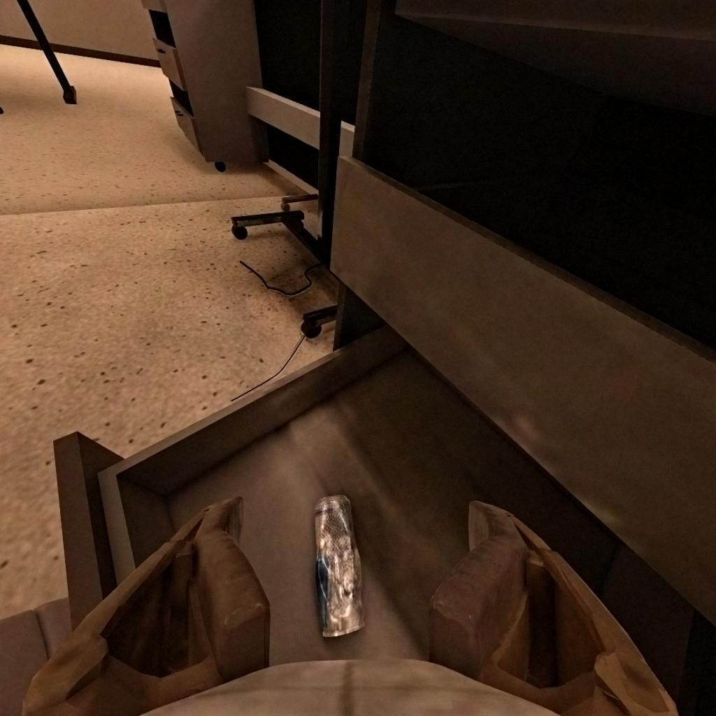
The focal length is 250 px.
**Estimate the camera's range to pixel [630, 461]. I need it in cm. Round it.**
16

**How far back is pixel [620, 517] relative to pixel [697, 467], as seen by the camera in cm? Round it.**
4

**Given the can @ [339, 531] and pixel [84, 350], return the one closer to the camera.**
can @ [339, 531]

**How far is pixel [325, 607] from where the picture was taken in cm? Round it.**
28

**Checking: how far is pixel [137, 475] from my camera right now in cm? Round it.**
29

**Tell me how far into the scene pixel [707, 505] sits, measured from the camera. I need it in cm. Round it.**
14

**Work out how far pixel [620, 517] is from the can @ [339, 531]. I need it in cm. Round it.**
28

